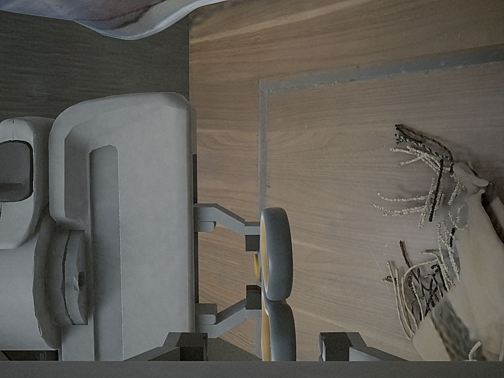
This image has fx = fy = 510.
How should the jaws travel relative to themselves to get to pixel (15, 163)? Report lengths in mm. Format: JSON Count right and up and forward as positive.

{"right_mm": -124, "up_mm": 69, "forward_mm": 70}

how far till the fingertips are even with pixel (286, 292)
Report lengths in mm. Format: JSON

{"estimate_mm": 17}

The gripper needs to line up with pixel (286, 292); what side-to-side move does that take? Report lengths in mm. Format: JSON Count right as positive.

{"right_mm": 10}

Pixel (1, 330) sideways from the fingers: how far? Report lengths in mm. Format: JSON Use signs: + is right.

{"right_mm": -131}

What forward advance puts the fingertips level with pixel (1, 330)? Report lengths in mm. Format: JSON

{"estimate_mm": 64}

